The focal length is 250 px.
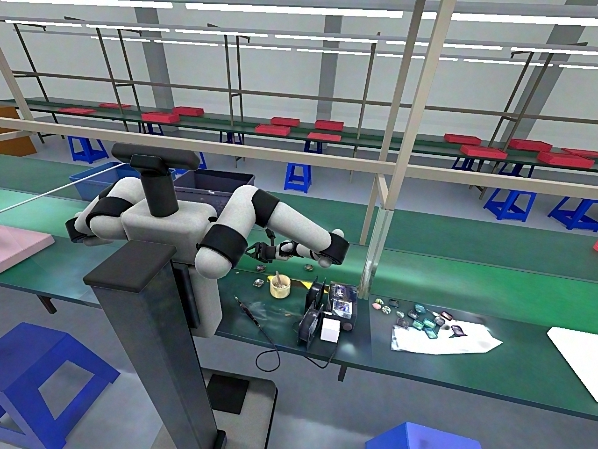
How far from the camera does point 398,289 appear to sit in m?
1.171

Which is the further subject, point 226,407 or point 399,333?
point 226,407

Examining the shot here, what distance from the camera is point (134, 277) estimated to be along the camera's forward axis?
1.503 ft

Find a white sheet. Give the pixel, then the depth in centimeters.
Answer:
(421, 343), 93.6 centimeters

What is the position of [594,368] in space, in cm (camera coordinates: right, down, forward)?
(101.2, 49.3, 85.4)

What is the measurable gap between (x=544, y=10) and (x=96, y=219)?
6.490 feet

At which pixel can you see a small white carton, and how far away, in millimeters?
(332, 333), 897 millimeters

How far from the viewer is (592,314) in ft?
3.655

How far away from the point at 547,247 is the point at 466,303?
0.933 metres

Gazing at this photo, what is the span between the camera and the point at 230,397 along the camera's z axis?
1.204 metres

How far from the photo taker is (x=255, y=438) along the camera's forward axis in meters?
1.083

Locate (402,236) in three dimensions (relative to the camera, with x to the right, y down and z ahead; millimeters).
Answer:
(650, 77, 1556)

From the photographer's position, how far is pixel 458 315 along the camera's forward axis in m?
1.060

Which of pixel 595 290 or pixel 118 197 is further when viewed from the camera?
pixel 595 290

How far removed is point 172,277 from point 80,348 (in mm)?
1153

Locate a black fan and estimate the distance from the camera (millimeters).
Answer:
(310,317), 868 millimeters

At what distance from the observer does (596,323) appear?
107.3cm

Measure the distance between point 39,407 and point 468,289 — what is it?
1.992 metres

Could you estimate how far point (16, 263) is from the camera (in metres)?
1.155

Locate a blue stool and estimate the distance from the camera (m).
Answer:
(45, 346), 1.105 m

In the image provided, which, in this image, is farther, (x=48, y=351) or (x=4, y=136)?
(x=4, y=136)
